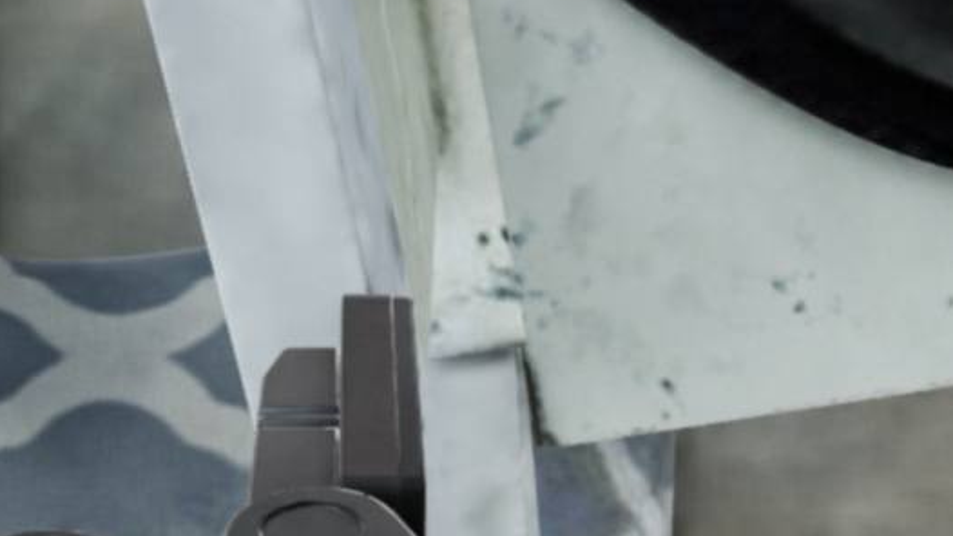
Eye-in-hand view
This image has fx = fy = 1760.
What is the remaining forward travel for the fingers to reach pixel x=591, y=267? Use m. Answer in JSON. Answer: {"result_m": 0.272}
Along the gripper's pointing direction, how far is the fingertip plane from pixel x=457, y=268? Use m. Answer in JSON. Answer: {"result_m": 0.273}
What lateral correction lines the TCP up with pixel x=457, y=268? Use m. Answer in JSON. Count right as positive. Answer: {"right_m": -0.019}
